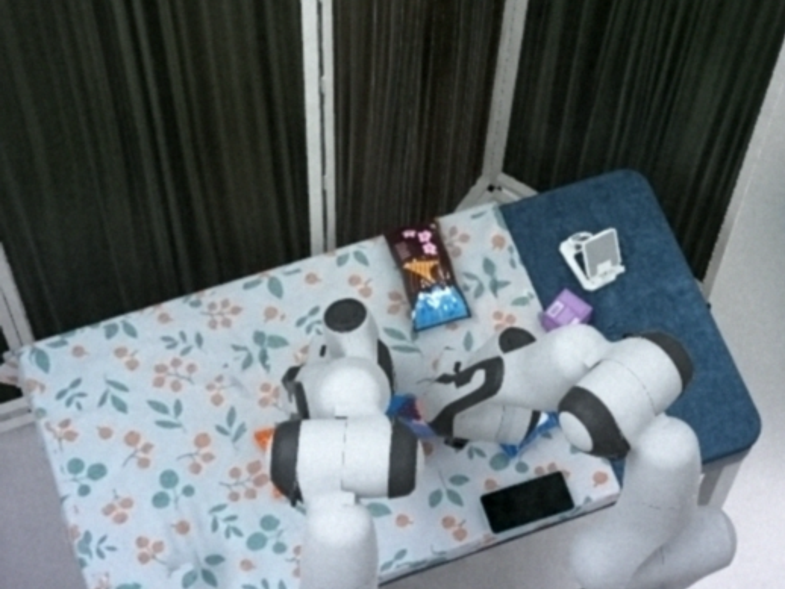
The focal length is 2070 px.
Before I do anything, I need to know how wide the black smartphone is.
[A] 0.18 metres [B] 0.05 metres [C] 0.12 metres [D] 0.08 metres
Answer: D
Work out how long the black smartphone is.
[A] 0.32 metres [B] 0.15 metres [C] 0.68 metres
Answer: B
